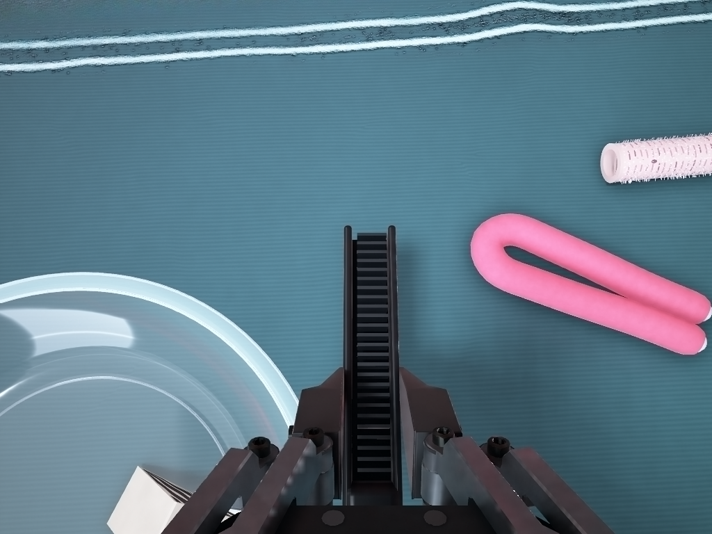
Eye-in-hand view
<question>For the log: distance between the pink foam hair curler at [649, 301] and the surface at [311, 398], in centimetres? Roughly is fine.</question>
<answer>20 cm</answer>
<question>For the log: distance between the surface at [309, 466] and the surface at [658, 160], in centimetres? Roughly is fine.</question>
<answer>26 cm</answer>
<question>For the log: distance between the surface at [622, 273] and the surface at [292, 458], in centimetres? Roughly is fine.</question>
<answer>22 cm</answer>
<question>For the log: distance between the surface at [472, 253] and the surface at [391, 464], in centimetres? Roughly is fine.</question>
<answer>13 cm</answer>
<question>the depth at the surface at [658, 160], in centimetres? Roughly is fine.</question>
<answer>29 cm</answer>
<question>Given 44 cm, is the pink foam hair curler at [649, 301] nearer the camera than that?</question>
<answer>Yes</answer>
